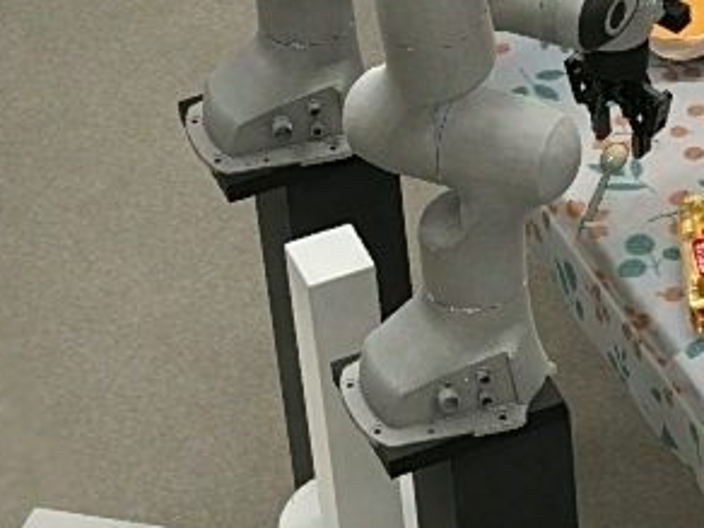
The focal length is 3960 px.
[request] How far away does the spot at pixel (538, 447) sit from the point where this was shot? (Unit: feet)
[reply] 14.0 ft
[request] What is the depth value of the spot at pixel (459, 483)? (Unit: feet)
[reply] 13.9 ft
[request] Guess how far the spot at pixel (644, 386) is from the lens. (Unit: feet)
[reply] 14.3 ft
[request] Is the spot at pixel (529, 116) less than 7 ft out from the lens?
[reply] no
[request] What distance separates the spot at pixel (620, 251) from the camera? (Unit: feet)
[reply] 14.5 ft
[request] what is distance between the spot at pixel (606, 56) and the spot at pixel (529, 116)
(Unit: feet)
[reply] 1.1 ft
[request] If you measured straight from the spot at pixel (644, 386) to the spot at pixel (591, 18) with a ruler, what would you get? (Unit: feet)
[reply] 1.5 ft
